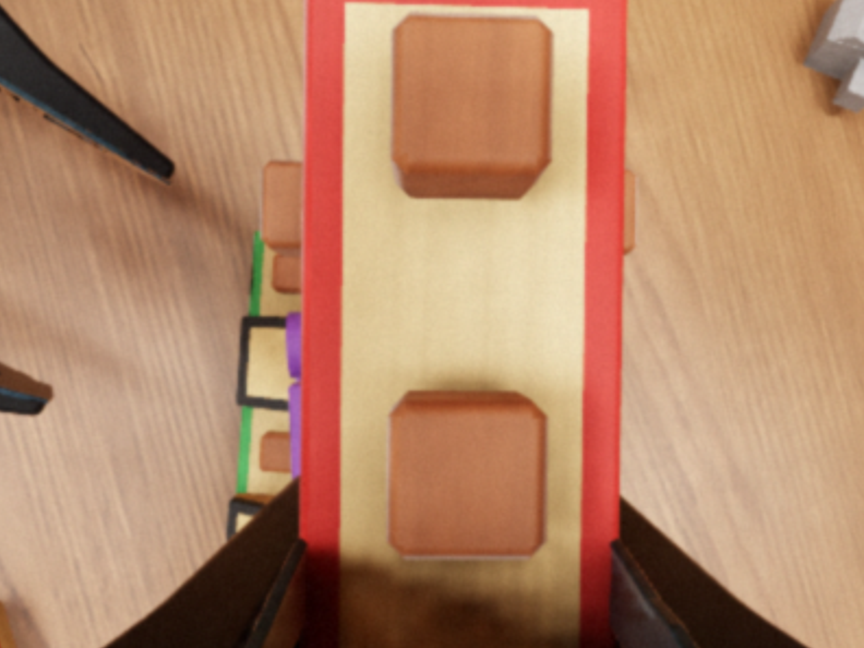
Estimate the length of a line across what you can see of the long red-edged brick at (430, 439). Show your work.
Physical size: about 3.1 cm
Edges: (301, 438), (619, 441)
Size in pixels = sqrt((619 - 301)^2 + (441 - 438)^2) = 318 px
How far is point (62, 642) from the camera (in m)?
0.279
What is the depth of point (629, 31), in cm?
30.3
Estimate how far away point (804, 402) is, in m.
0.310
